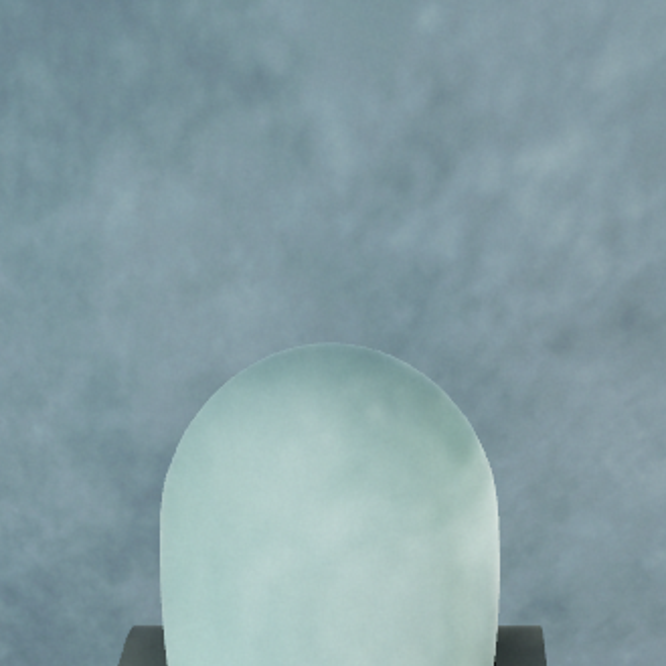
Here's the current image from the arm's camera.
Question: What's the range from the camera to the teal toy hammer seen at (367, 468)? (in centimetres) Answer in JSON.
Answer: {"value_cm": 9.8}

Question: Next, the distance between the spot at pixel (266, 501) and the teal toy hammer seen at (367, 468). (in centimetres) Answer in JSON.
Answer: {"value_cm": 0.9}

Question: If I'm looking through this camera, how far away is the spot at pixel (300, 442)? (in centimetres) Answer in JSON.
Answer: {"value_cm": 9.9}

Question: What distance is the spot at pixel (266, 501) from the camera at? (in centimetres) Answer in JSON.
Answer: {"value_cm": 9.8}

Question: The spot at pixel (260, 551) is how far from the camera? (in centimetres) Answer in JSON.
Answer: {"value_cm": 9.8}

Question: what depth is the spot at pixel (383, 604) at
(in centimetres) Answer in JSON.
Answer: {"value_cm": 9.8}

